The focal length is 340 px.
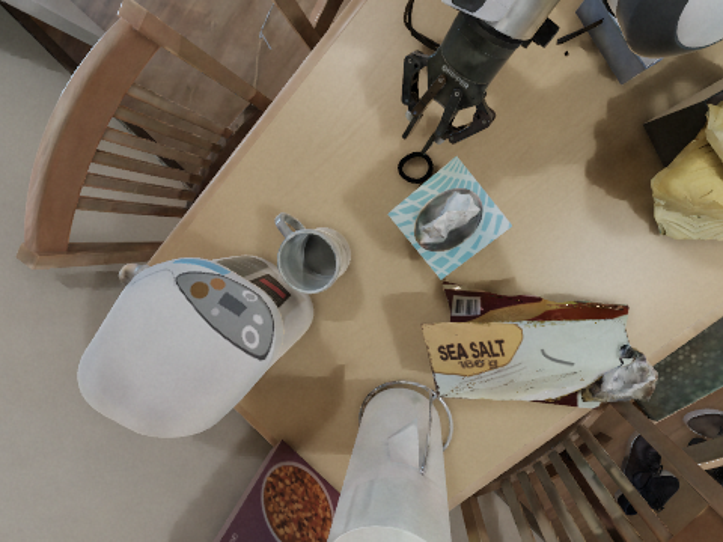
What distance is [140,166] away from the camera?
68.6cm

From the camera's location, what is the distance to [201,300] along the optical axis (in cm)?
40.0

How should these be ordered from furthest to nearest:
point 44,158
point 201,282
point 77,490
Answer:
1. point 44,158
2. point 77,490
3. point 201,282

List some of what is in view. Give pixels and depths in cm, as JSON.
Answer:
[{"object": "snack bag", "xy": [550, 347], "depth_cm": 43.8}, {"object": "grey mug", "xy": [324, 256], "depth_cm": 59.8}, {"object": "tissue box", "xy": [461, 225], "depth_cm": 43.5}, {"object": "white water boiler", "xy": [192, 377], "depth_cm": 39.8}]

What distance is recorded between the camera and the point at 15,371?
1.665ft

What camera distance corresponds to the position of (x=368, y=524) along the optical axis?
1.148 feet

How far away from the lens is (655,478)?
1306 mm

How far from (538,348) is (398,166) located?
0.34 meters

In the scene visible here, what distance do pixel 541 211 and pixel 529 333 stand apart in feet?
0.68

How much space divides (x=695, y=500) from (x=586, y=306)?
1.53m

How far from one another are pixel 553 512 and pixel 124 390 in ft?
5.70

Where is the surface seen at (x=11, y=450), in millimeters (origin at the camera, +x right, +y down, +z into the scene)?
(-447, 230, 441)

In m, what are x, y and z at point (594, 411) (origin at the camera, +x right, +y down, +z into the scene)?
(0.538, 0.325, 0.780)

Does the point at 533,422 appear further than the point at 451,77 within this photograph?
Yes

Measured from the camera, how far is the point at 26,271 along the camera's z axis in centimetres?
63.0

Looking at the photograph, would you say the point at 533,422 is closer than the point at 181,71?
Yes

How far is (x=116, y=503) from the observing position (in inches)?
18.83

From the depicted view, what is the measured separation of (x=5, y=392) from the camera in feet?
1.58
